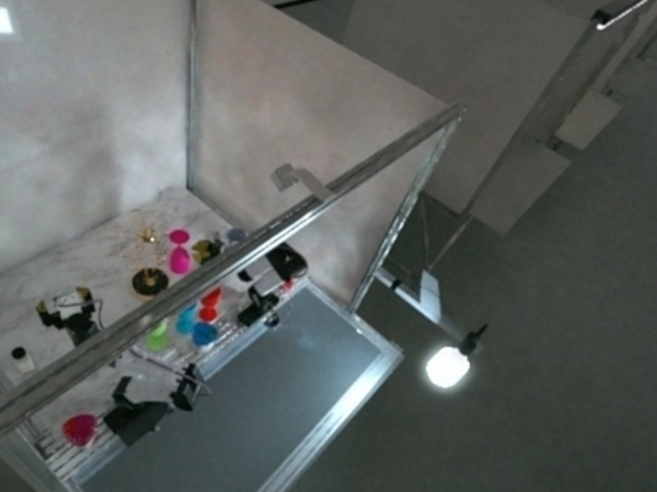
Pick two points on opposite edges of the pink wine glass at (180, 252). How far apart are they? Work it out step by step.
Physical size ≈ 17.9 cm
Opposite edges: (180, 229), (180, 274)
Size in pixels = 274 − 229 = 45 px
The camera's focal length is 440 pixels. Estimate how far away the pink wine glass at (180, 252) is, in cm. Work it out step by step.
Distance = focal length × physical size / size in pixels = 440 × 17.9 / 45 = 175.0 cm
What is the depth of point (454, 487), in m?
2.297
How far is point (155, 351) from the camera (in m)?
1.632
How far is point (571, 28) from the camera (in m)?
1.727
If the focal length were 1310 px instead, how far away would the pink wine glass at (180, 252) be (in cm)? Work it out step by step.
Distance = focal length × physical size / size in pixels = 1310 × 17.9 / 45 = 521.1 cm
